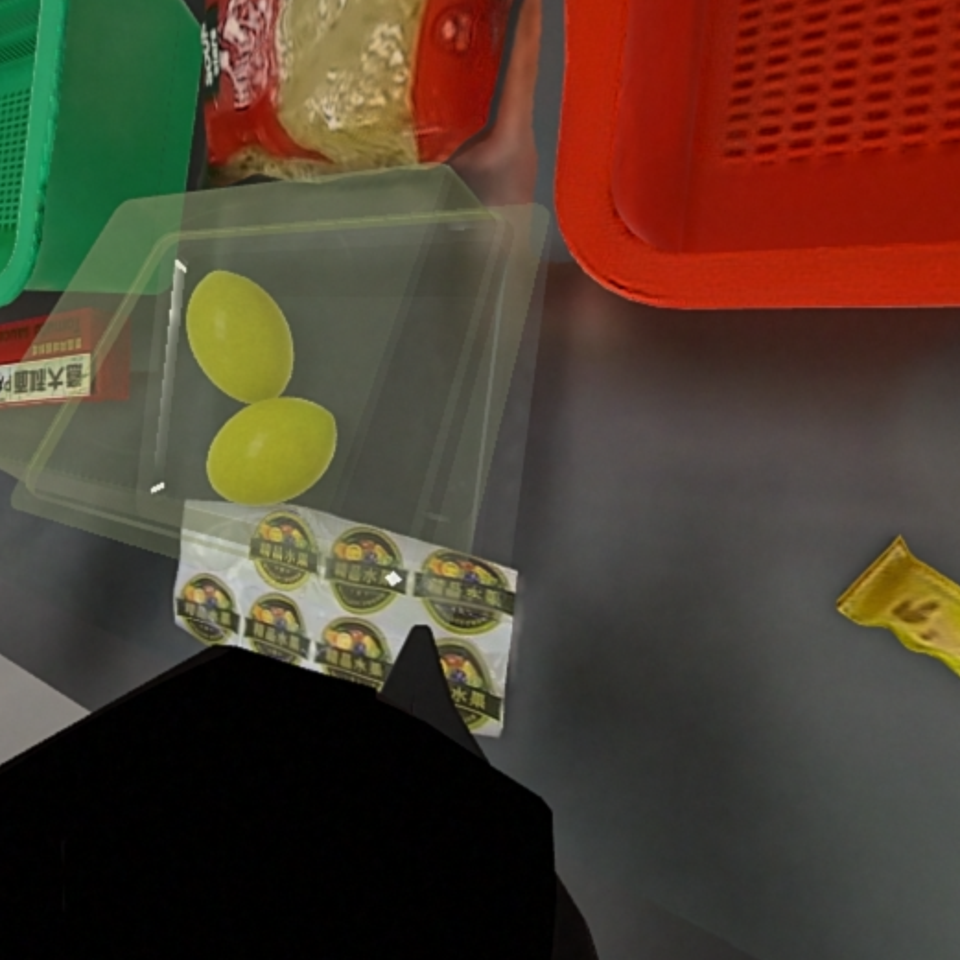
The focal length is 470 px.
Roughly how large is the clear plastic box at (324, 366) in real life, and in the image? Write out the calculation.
Real span ~ 20.7 cm
Edge pixels: (68, 286), (526, 429)
Apparent span = sqrt((526 - 68)**2 + (429 - 286)**2) = 480 px
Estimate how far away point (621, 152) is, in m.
0.133
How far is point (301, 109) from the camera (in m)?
0.254
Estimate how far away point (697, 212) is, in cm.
20.5
